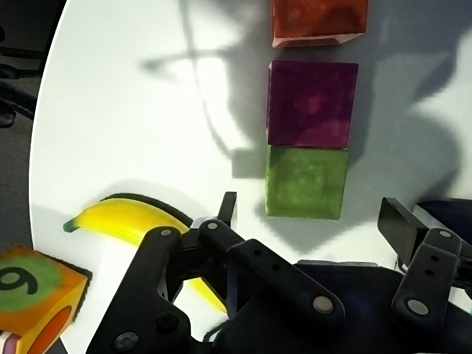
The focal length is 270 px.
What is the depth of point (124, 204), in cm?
23.2
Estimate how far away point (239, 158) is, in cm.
24.0
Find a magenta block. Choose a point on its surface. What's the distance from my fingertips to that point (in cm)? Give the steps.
Where the fingertips would meet: at (304, 199), depth ~ 17.3 cm
Magenta block: at (310, 120), depth ~ 17.7 cm
Ahead = object depth - fingertip depth = 17.7 - 17.3 = 0.4 cm
Right of the fingertips ~ 0.5 cm
Down from the fingertips ~ -5.2 cm
Straight-line distance = sqrt(ahead**2 + right**2 + down**2) = sqrt(0.4**2 + 0.5**2 + (-5.2)**2) = 5.2 cm
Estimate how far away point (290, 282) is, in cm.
7.9
